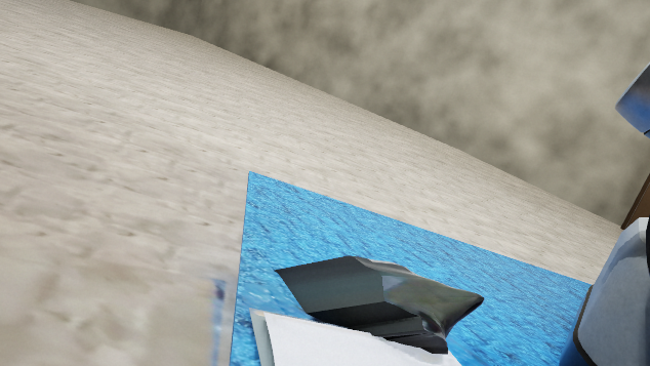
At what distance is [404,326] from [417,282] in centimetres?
5.7

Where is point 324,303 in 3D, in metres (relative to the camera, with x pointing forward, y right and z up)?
(0.655, -0.001, -0.149)

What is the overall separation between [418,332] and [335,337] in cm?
9.3

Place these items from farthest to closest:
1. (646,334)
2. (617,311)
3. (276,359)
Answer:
(617,311) → (646,334) → (276,359)

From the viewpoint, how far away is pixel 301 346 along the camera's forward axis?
553 mm

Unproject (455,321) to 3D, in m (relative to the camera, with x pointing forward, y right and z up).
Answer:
(0.625, 0.153, -0.162)

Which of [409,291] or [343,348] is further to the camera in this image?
[409,291]

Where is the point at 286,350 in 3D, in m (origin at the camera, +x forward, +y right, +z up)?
(0.538, -0.039, -0.169)

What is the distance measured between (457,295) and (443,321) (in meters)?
0.034

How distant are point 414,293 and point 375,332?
0.210ft

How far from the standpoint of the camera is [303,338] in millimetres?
567

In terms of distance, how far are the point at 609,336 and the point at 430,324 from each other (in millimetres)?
212

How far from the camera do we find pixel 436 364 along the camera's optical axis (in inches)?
23.92

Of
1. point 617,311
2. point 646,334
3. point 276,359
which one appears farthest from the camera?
point 617,311

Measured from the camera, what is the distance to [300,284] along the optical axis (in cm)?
69.6

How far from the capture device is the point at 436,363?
2.000 ft

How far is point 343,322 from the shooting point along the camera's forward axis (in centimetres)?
64.6

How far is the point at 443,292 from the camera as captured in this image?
624 millimetres

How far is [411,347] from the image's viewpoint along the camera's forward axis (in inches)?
24.65

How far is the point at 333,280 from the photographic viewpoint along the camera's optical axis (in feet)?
2.204

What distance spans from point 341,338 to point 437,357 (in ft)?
0.401
